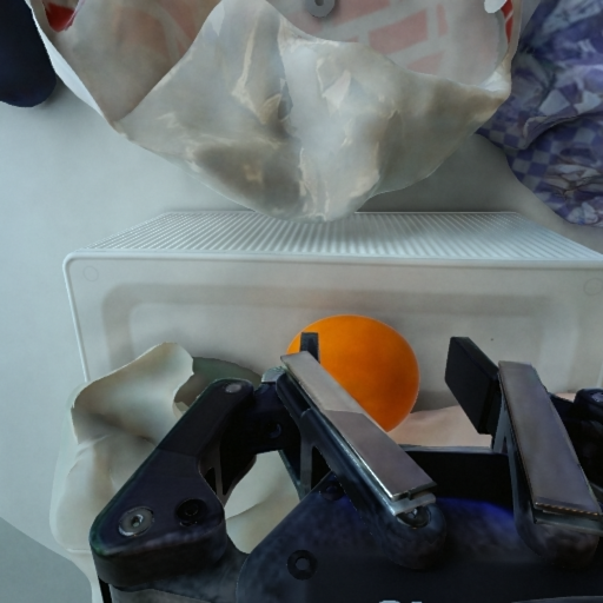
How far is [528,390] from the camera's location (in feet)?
0.325

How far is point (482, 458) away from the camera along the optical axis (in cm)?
9.0

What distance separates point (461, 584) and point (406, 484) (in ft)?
0.053

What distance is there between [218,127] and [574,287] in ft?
0.766

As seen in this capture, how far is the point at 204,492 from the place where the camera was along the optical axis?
0.076 meters

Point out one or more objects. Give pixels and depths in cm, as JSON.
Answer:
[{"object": "washer", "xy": [326, 10], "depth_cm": 32.5}]

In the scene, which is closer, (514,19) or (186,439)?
(186,439)

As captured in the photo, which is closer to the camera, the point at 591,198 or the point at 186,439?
the point at 186,439

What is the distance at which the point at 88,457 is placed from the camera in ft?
0.638

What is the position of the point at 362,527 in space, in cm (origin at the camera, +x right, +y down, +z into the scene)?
(1.1, 4.2, 7.2)

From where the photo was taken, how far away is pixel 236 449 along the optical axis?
0.114 meters

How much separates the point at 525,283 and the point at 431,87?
12.5cm

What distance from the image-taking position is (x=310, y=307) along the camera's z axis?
25.2cm

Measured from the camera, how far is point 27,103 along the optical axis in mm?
350

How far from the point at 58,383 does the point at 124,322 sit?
29.7cm

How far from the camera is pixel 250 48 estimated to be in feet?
0.750

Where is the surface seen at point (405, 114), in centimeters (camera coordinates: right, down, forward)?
(5.9, -10.6, 21.8)

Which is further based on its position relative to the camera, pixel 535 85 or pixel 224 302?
pixel 535 85
